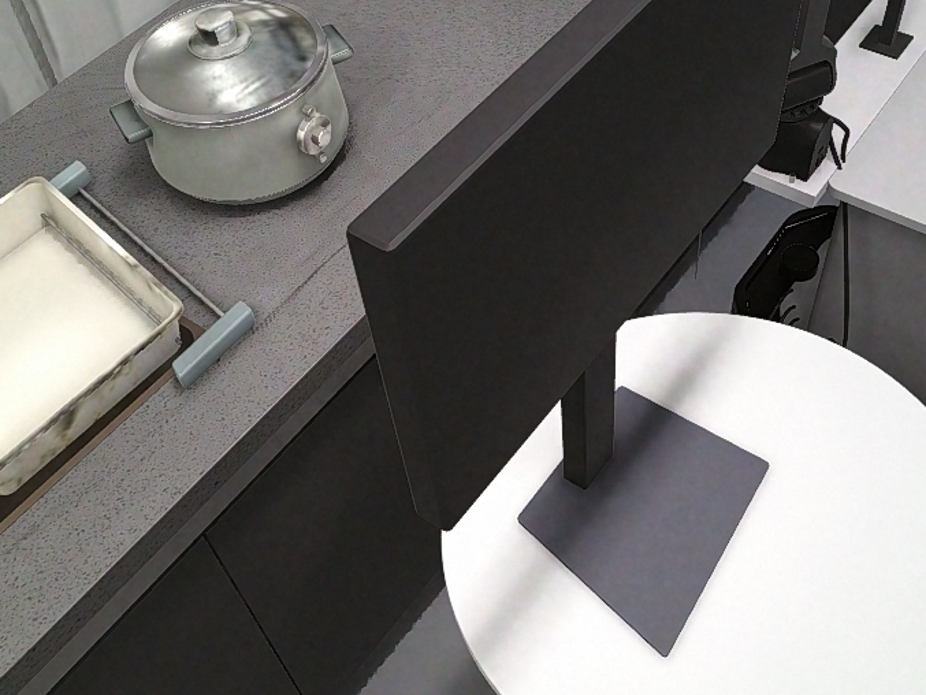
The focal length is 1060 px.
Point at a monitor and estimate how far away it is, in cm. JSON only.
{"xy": [564, 238], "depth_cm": 74.3}
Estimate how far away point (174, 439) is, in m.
1.080
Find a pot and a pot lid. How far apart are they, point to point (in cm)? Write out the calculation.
Pot: pixel (256, 156), depth ≈ 120.0 cm
Pot lid: pixel (249, 62), depth ≈ 118.5 cm
Gap across the image ≈ 10.3 cm
Depth gap = 120.0 − 118.5 = 1.5 cm
Straight-line distance = √(gap across the image² + depth gap²) = √(10.3² + 1.5²) = 10.4 cm
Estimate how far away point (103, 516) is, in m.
1.031
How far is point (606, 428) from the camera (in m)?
1.140
